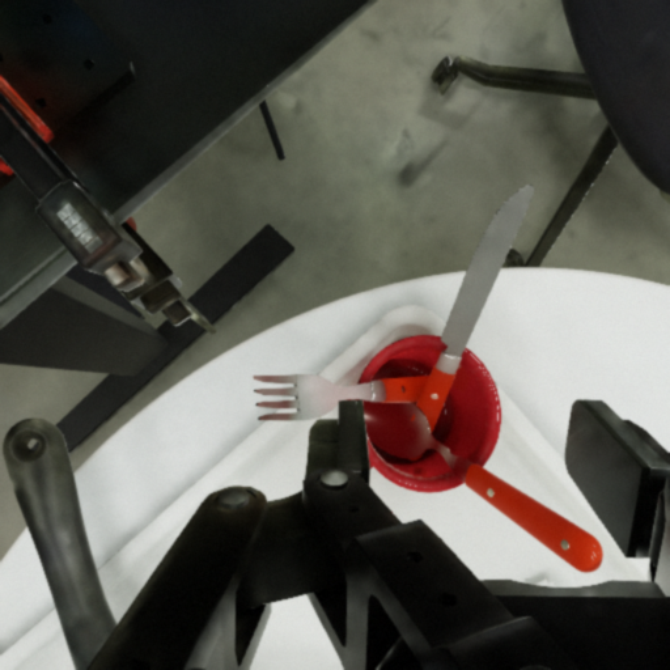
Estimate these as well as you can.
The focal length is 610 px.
**Question:** Could you check which is nearer to the camera, the surface at 538,18 or the knife @ 496,230?
**Answer:** knife @ 496,230

**Question:** distance camera the red handled utensil @ 577,554
Use centimetres. Just the number.
**Answer:** 28.0

**Question:** How far off is the fork @ 317,395 from whoever took this picture (centimetres)? Just the number.
**Answer:** 32.6

**Question:** Is the frying pan @ 92,611 more than 40 centimeters from where the picture was taken? Write 1 for yes and 0 for no.
**Answer:** 0

**Question:** Find the distance between the surface at 369,284 and the camera. Use centimetres. Just the number.
**Answer:** 119.7

**Question:** Tell me how far into the scene the surface at 590,548 sits, measured from the camera. Use centimetres. Just the number.
**Answer:** 27.5

**Question:** How far back from the lens is the surface at 119,592 (centimetres)? Just the number.
**Answer:** 40.7

